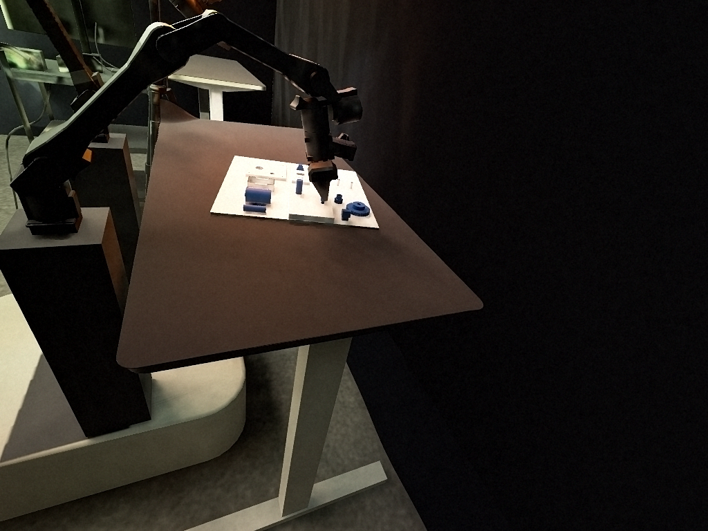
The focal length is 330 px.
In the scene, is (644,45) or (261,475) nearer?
(644,45)

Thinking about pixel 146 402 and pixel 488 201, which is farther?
pixel 488 201

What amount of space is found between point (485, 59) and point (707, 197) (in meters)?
0.712

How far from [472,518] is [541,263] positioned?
875mm

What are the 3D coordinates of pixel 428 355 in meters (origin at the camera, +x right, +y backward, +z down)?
(0.322, -1.434, 0.391)

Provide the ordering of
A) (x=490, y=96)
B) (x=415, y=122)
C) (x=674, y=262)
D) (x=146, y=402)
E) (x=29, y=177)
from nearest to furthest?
(x=29, y=177) → (x=674, y=262) → (x=146, y=402) → (x=490, y=96) → (x=415, y=122)

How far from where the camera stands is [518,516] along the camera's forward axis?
106.9 centimetres

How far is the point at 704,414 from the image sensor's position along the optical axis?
0.644 metres

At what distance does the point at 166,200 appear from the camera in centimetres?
73.6

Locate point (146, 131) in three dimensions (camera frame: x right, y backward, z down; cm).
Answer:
(-127.1, -203.3, -82.1)

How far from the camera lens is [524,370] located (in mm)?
1006

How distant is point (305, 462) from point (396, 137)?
1.321 meters

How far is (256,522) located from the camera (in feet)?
3.175

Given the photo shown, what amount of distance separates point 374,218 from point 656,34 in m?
0.675

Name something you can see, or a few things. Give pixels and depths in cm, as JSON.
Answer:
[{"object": "table", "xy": [221, 75], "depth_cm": 223.1}]

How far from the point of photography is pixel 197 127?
47.38 inches

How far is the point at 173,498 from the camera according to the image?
3.278ft

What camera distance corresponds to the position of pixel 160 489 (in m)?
1.011
